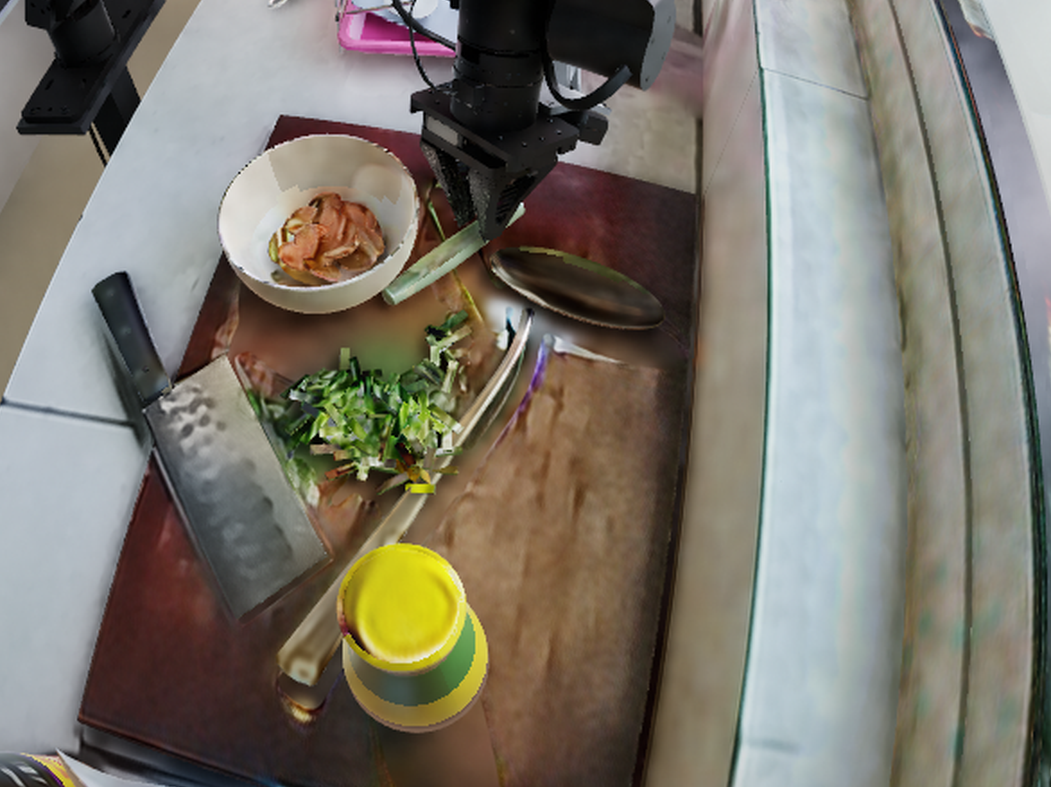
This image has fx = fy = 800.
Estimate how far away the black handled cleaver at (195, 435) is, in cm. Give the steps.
Physical span: about 7.2 cm
Endpoints: (159, 454), (250, 408)
Span in the image = sqrt((250 - 159)^2 + (454 - 408)^2) = 102 px
Depth = focal length * physical span / span in the image = 800 * 7.2 / 102 = 56.5 cm
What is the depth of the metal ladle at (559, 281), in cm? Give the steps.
Physical span: about 13.5 cm
Endpoints: (489, 258), (665, 316)
Span in the image = sqrt((665 - 489)^2 + (316 - 258)^2) = 185 px
Depth = focal length * physical span / span in the image = 800 * 13.5 / 185 = 58.4 cm
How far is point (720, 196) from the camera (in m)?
0.554
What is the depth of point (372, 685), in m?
0.307
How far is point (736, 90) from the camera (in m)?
0.531
